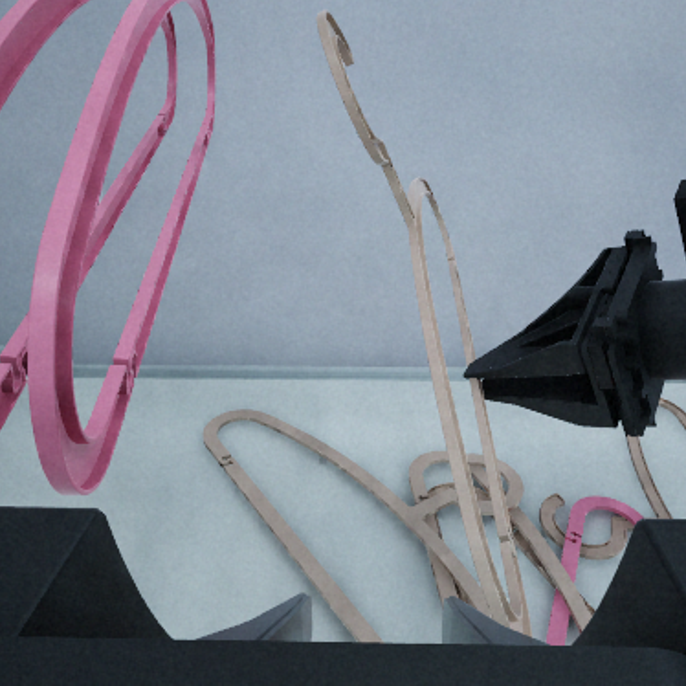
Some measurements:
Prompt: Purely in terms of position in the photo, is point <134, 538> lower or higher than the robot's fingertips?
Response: In the photo, point <134, 538> appears higher than the robot's fingertips.

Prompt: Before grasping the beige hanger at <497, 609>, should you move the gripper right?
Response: Yes

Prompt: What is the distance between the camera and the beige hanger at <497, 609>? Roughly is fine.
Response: Roughly 23 cm.

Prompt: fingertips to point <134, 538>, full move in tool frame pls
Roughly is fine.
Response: Using the gripper's own axes, the move from the fingertips to point <134, 538> is 20 cm to the left, 27 cm down and 29 cm forward.

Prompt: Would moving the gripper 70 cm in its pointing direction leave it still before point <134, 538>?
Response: No

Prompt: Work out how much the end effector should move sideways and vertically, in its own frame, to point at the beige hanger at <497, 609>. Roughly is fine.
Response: The gripper should go 4 cm to the right and 6 cm down.

